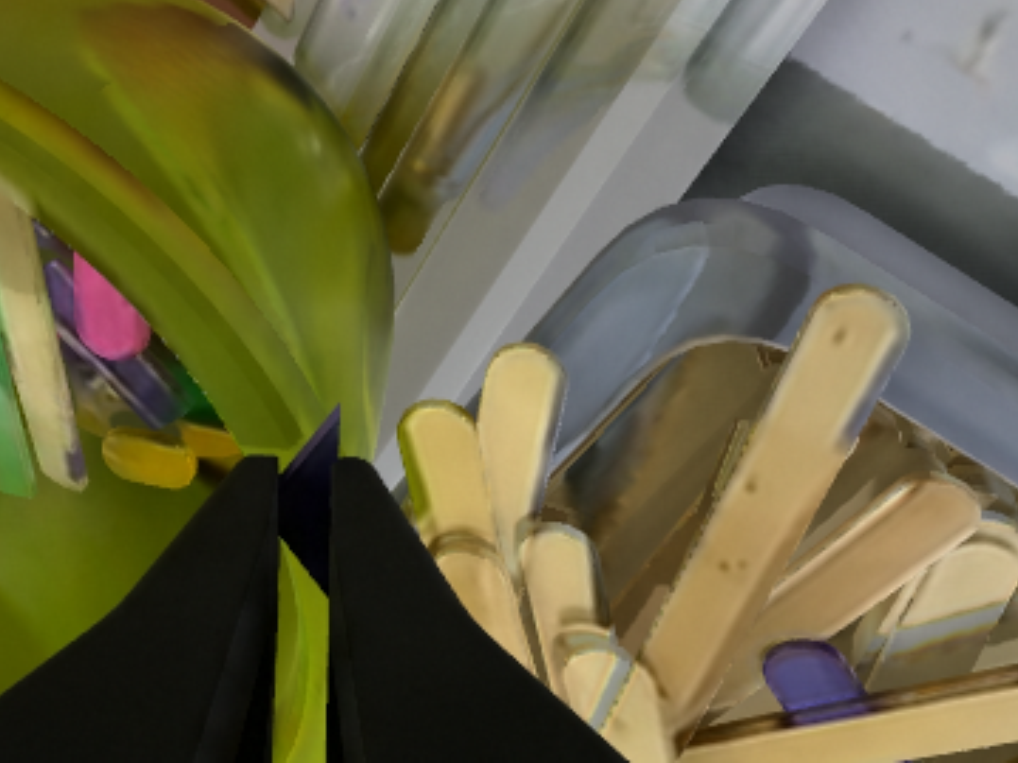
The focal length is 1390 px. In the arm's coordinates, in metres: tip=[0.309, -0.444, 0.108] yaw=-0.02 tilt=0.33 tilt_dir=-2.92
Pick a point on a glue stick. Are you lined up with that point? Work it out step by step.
Glue stick: pixel (613, 29)
Spot straight below the gripper: (534, 68)
Gap right in the picture ≈ 0.011 m
Gap up in the picture ≈ 0.009 m
Picture right, in the arm's axes = (cos(yaw), sin(yaw)) = (cos(-0.02), sin(-0.02)) = (1.000, -0.020)
Picture up, in the arm's axes = (-sin(yaw), cos(yaw)) = (0.020, 1.000)
Move = gap right * picture right + gap up * picture up = 0.011 * (1.000, -0.020) + 0.009 * (0.020, 1.000) = (0.011, 0.009) m
Target = tip + move = (0.309, -0.444) + (0.011, 0.009) = (0.320, -0.435) m
Distance to move = sqrt(0.011^2 + 0.009^2) = 0.014 m
Lined up (within 0.02 m)? 0.014 < 0.02, so yes
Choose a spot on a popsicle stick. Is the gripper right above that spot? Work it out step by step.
Popsicle stick: pixel (650, 716)
Spot straight below the gripper: (534, 68)
Gap right in the picture ≈ 0.032 m
Gap up in the picture ≈ -0.051 m
Picture right, in the arm's axes = (cos(yaw), sin(yaw)) = (cos(-0.02), sin(-0.02)) = (1.000, -0.020)
Picture up, in the arm's axes = (-sin(yaw), cos(yaw)) = (0.020, 1.000)
Move = gap right * picture right + gap up * picture up = 0.032 * (1.000, -0.020) + (-0.051) * (0.020, 1.000) = (0.031, -0.052) m
Target = tip + move = (0.309, -0.444) + (0.031, -0.052) = (0.340, -0.496) m
Distance to move = sqrt(0.031^2 + (-0.052)^2) = 0.061 m
Lined up (within 0.02 m)? 0.061 >= 0.02, so no
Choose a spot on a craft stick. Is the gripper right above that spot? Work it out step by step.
Craft stick: pixel (588, 619)
Spot straight below the gripper: (534, 68)
Gap right in the picture ≈ 0.023 m
Gap up in the picture ≈ -0.045 m
Picture right, in the arm's axes = (cos(yaw), sin(yaw)) = (cos(-0.02), sin(-0.02)) = (1.000, -0.020)
Picture up, in the arm's axes = (-sin(yaw), cos(yaw)) = (0.020, 1.000)
Move = gap right * picture right + gap up * picture up = 0.023 * (1.000, -0.020) + (-0.045) * (0.020, 1.000) = (0.022, -0.045) m
Target = tip + move = (0.309, -0.444) + (0.022, -0.045) = (0.331, -0.489) m
Distance to move = sqrt(0.022^2 + (-0.045)^2) = 0.050 m
Lined up (within 0.02 m)? 0.050 >= 0.02, so no
